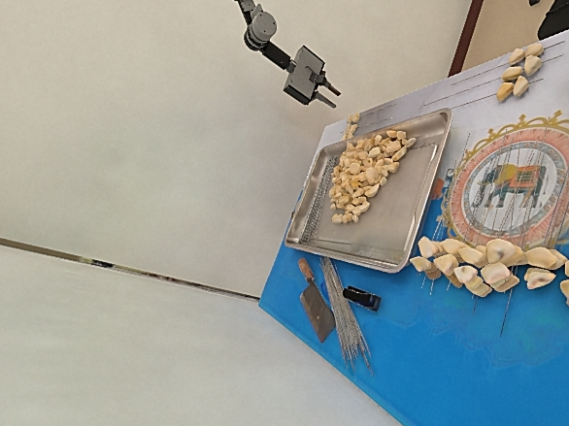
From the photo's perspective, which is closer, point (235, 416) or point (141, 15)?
point (235, 416)

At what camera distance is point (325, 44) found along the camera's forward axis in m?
1.416

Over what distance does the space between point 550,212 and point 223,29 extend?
1.249 m

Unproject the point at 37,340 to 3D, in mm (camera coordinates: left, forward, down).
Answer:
(345, 512, 195)

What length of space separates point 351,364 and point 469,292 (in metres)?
0.333

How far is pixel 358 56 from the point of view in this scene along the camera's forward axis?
4.878 ft

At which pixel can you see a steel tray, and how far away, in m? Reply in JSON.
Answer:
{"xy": [400, 228], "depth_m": 0.669}

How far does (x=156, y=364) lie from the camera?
1.708 feet

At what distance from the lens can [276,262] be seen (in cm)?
122.3

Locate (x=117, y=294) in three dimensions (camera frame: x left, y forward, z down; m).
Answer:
(0.400, 0.858, 0.221)

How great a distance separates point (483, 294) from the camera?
42.8cm

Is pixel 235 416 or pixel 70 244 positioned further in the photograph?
pixel 70 244

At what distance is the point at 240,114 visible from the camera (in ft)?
4.188

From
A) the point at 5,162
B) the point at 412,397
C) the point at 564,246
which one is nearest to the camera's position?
the point at 564,246

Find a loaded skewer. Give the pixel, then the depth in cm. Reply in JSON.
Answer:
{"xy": [496, 260], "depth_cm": 39.3}

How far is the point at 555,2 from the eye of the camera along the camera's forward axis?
1.012m

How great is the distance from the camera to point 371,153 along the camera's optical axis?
2.691ft

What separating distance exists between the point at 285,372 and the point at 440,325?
0.339 metres

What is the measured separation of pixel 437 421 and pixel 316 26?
1.522 m
